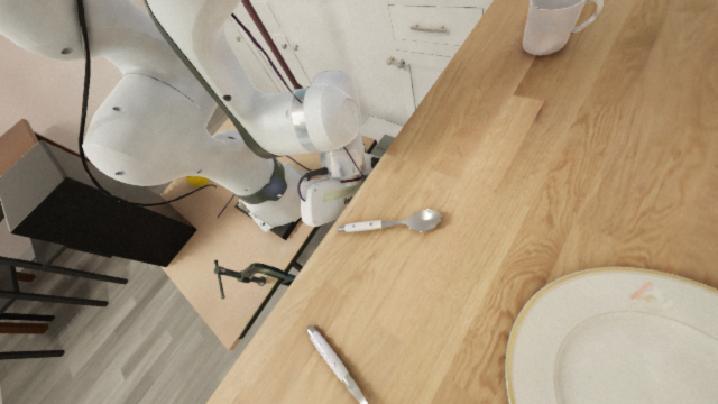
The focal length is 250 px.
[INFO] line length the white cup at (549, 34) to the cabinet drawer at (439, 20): 51cm
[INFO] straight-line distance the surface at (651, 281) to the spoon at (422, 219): 25cm
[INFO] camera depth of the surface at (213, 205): 76cm
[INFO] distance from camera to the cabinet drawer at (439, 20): 83cm
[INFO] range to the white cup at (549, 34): 43cm
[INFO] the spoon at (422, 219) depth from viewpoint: 39cm
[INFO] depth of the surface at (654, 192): 32cm
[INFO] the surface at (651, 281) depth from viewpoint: 26cm
